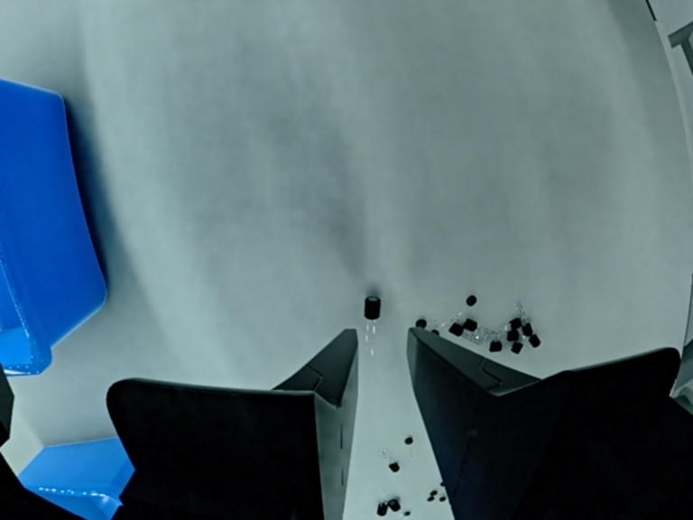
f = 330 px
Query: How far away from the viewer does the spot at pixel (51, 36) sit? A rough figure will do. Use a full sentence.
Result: The spot at pixel (51, 36) lies at roughly 9 cm from the camera.
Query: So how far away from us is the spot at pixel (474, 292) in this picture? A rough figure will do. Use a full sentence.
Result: From where the picture was taken, the spot at pixel (474, 292) is about 13 cm away.
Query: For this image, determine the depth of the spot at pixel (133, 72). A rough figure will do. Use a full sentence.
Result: The spot at pixel (133, 72) appears at a camera distance of 11 cm.
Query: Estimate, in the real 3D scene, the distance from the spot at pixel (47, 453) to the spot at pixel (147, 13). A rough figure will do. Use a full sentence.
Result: As the crow flies, the spot at pixel (47, 453) to the spot at pixel (147, 13) is 29 cm.
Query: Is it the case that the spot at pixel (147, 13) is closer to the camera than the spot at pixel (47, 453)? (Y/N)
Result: Y
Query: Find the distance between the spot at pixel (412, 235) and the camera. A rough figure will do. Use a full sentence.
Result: The camera sees the spot at pixel (412, 235) at a depth of 13 cm.
